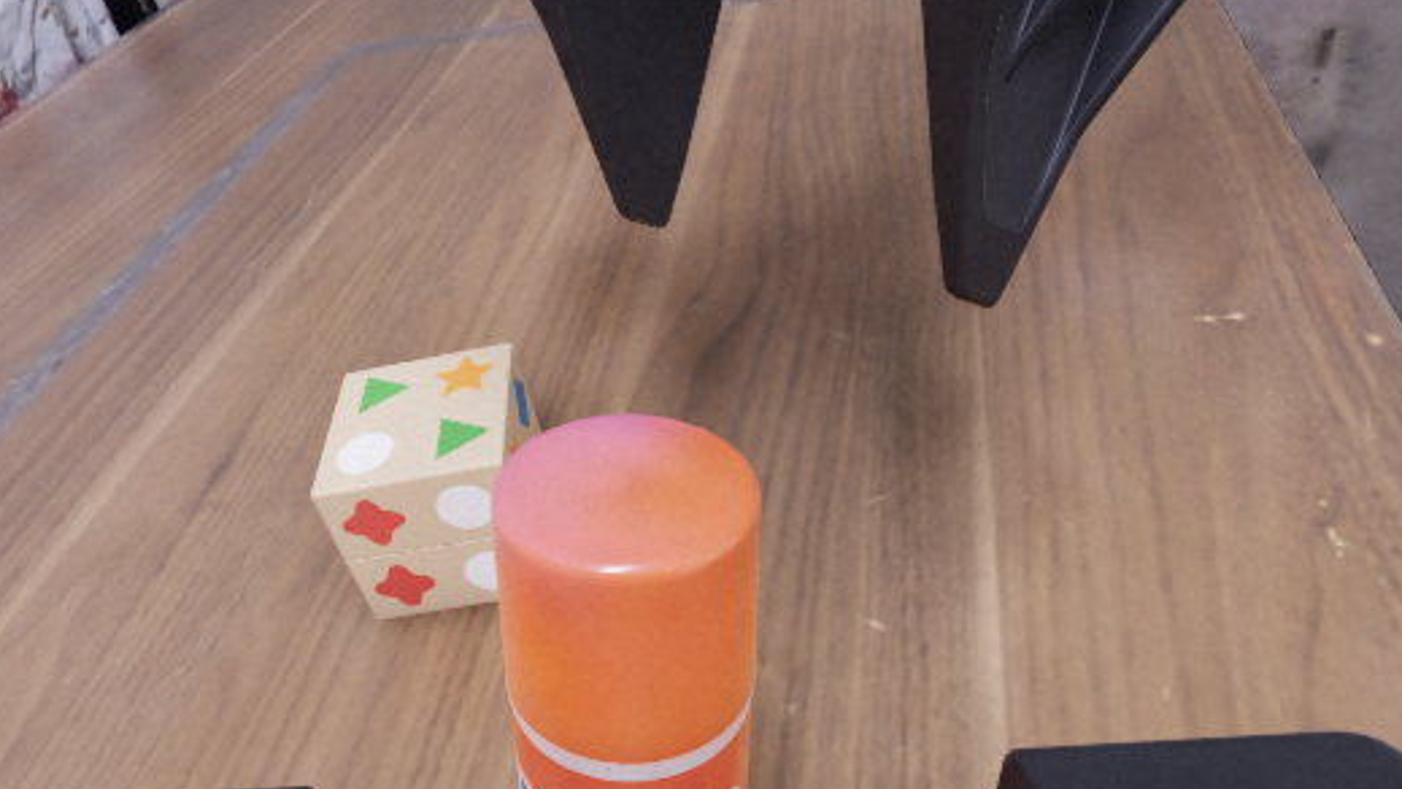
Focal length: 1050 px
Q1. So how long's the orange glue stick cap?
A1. 3.6 cm

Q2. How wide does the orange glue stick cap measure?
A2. 2.5 cm

